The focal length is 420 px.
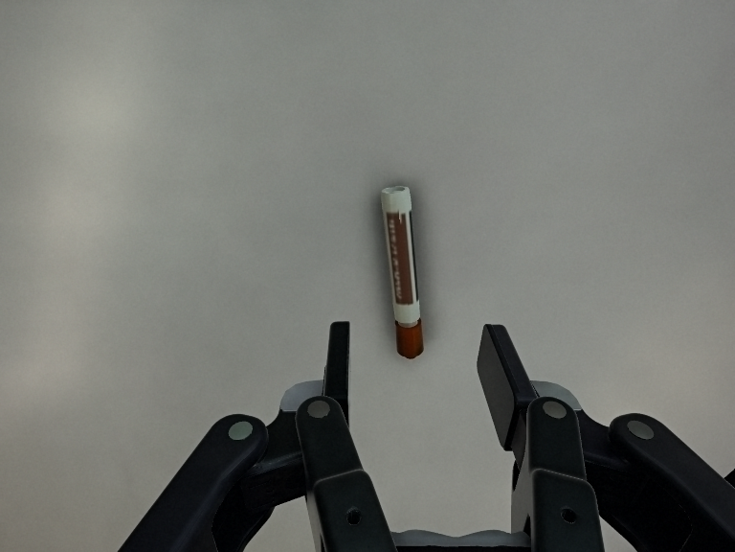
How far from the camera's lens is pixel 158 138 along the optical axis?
253 mm

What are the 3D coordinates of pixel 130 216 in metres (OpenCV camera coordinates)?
(-0.155, -0.039, 0.273)

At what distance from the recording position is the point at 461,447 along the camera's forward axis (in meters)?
0.351

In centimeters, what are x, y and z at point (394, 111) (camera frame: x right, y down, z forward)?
(1.6, -9.5, 24.3)

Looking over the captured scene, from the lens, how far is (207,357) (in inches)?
12.57

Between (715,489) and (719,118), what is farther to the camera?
(719,118)

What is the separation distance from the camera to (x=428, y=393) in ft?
1.077

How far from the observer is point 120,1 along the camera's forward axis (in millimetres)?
224

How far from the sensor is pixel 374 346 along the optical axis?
31.1 centimetres

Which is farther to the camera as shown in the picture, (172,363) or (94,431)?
(94,431)

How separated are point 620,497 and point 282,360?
25.0cm

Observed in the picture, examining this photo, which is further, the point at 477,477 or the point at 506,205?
the point at 477,477

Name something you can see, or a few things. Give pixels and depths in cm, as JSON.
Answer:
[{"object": "marker", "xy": [410, 315], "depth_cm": 27.8}]

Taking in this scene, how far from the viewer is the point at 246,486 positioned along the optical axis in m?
0.099

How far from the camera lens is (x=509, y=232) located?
0.892ft

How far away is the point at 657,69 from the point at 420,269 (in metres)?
0.173

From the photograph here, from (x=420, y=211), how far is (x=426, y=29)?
10.1 cm

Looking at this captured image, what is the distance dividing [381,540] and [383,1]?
0.790ft
